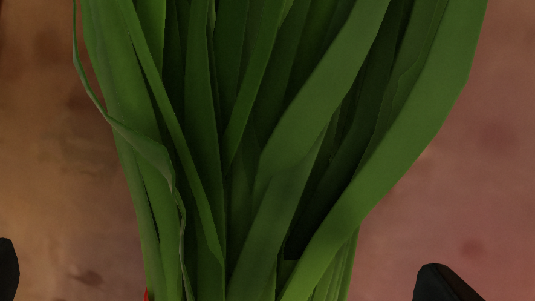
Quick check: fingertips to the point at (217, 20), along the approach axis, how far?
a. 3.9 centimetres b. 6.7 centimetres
a
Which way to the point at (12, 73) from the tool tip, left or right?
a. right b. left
b
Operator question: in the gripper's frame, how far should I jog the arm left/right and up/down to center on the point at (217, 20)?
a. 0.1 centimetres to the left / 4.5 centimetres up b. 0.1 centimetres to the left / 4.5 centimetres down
a
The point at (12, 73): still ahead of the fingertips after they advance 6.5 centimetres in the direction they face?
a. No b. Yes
b
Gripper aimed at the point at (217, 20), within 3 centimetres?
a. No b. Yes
a
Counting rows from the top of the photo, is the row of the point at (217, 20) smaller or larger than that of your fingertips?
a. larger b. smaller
b
